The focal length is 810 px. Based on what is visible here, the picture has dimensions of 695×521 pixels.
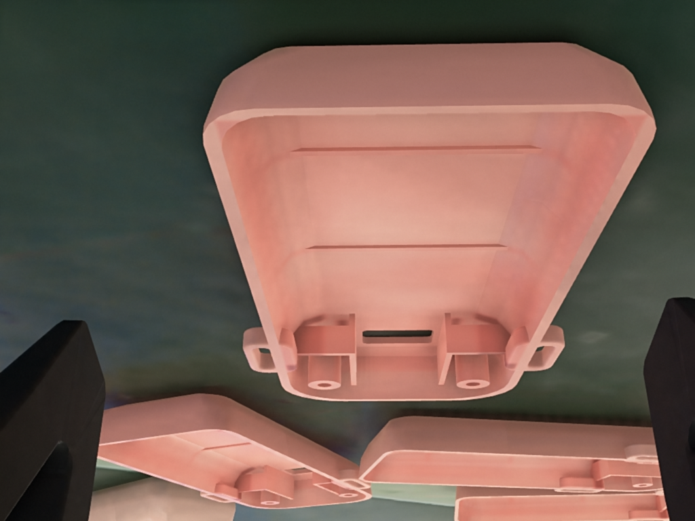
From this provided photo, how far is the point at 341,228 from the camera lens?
11.1 centimetres

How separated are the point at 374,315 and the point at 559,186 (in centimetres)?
5.2

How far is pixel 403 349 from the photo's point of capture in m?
0.15

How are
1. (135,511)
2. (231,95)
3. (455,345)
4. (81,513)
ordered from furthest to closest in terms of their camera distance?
(135,511), (455,345), (81,513), (231,95)

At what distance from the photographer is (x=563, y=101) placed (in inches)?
2.79

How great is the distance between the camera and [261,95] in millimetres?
72

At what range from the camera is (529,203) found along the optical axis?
103 millimetres

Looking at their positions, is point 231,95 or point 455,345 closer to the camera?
point 231,95

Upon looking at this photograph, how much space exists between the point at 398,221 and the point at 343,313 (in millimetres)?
34

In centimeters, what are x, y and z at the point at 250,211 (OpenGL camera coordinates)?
(-1.1, 0.6, -9.3)

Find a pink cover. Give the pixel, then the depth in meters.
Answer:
(336, 193), 0.103 meters

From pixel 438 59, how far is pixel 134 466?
16.3 centimetres

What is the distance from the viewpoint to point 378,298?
133 millimetres

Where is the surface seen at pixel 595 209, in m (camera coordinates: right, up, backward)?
(0.027, 0.006, -0.089)

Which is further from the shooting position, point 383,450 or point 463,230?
point 383,450

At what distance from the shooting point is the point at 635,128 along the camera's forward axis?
74 millimetres

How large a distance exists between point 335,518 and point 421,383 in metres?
0.32

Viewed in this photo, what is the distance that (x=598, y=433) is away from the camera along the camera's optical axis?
205mm
